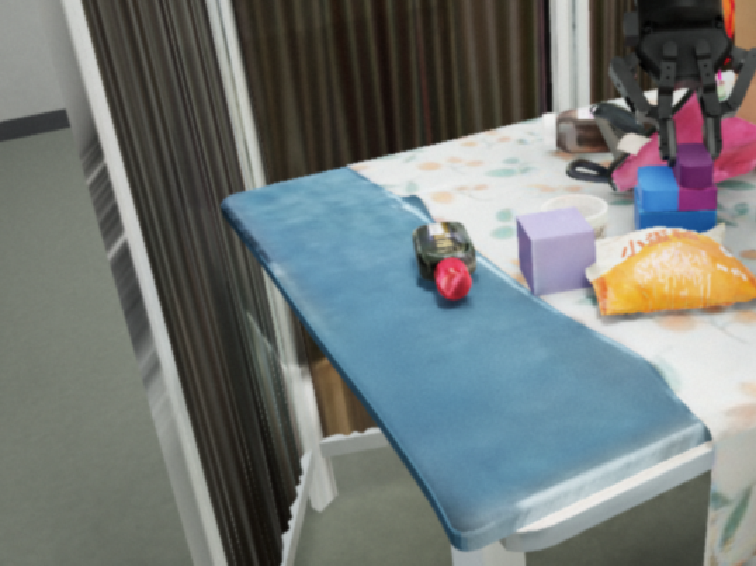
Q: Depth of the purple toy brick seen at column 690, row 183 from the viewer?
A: Approx. 71.8 cm.
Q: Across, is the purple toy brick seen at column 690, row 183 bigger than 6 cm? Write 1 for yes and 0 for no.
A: 0
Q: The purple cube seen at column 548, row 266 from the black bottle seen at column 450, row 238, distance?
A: Approx. 9.8 cm.
